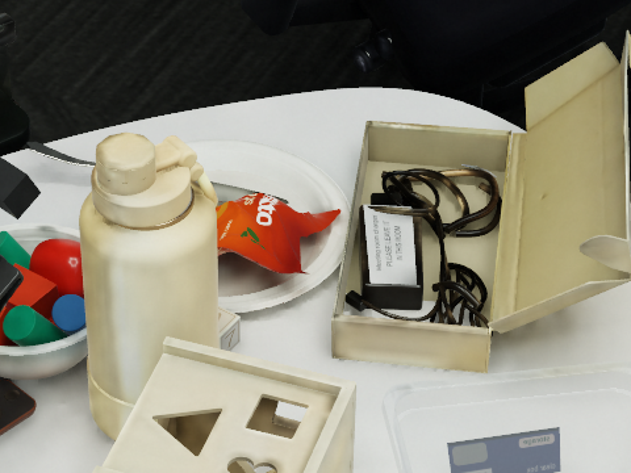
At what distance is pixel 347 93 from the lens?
1966 mm

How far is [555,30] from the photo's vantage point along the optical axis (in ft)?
8.00

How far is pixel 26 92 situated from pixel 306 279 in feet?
5.20

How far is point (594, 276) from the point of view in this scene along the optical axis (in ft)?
5.38

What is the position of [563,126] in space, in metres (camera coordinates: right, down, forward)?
(0.206, -0.091, 1.807)

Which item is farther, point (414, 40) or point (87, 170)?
point (414, 40)

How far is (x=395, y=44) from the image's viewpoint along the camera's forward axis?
241.0cm

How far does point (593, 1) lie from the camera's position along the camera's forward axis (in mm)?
2469

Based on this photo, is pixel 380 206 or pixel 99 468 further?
pixel 380 206

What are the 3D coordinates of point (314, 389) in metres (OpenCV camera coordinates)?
(0.000, 0.105, 1.487)

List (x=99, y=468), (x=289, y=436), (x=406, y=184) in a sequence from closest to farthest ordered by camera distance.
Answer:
(x=99, y=468), (x=289, y=436), (x=406, y=184)

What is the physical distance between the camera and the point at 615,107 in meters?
1.76

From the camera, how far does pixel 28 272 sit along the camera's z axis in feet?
5.44

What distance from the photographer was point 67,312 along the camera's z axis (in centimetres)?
163.8

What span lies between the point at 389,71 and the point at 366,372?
1.66 meters

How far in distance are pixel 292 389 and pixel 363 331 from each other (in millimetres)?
200

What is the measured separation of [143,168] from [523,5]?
1.03 metres
